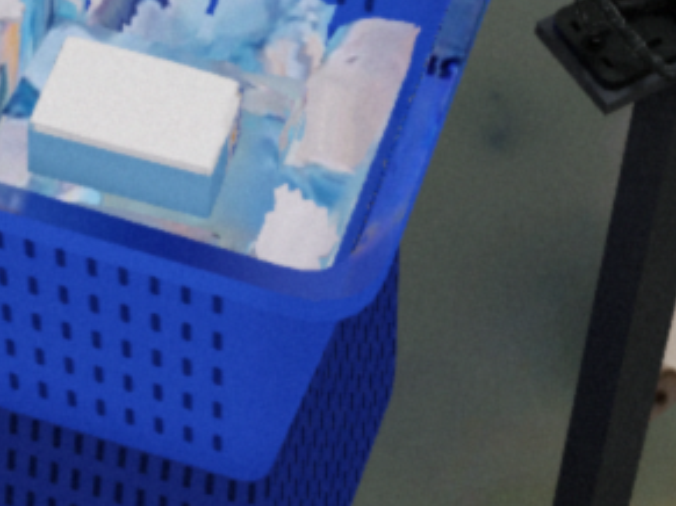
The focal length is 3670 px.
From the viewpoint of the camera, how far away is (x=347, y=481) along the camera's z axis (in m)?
3.15

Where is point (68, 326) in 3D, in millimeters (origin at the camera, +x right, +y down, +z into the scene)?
(-194, 53, 2636)

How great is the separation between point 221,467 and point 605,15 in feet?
1.91

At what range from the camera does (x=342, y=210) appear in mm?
2790

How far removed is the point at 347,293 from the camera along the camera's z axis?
2.45m

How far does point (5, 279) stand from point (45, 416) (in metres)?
0.21

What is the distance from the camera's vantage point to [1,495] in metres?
2.89

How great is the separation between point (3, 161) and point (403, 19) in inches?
13.67

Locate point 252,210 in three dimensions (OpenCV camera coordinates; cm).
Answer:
(-6.6, -3.3, 279.8)

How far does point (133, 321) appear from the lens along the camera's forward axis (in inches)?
102.15

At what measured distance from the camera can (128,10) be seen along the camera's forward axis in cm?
290.0

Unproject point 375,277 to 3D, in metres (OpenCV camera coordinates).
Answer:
(0.025, 0.016, 2.464)

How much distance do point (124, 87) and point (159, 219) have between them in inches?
6.11

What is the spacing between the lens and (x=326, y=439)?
2991mm

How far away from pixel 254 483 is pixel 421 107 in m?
0.38

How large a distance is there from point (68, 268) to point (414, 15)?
0.48 metres

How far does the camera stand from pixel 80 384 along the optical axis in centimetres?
271.7

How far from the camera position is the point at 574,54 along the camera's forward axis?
239.6 centimetres
